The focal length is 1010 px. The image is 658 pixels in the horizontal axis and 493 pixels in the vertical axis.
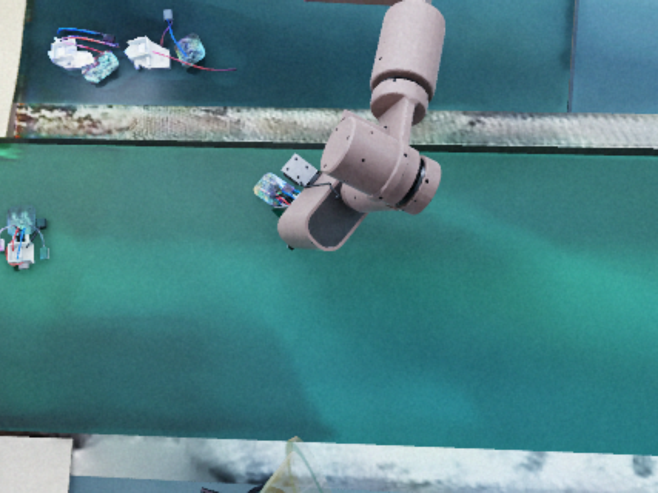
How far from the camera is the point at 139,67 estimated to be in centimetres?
138.7

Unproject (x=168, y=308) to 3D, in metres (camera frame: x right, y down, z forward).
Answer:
(-0.204, 0.080, 1.284)

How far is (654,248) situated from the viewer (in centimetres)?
131.7

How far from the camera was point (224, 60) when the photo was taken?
4.564ft

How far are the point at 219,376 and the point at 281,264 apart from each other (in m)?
0.165

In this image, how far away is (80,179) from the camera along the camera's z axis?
1339 millimetres

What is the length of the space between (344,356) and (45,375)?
37.4 cm

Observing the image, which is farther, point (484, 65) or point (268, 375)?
point (484, 65)

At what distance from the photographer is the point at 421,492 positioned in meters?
1.209

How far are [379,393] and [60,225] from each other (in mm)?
469

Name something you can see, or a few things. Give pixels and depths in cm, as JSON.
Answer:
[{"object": "circuit board assembly", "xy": [270, 185], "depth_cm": 133.5}, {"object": "circuit board assemblies", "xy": [193, 51], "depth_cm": 138.0}]

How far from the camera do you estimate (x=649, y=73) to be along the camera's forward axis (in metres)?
1.392

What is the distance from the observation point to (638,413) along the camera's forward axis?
1248 millimetres

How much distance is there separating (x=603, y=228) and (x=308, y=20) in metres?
0.492

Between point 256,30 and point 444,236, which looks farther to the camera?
point 256,30

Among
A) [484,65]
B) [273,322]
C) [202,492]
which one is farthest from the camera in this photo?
[484,65]

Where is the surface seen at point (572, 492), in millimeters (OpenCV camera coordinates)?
(290, 293, 1211)

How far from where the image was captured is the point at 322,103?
54.00 inches
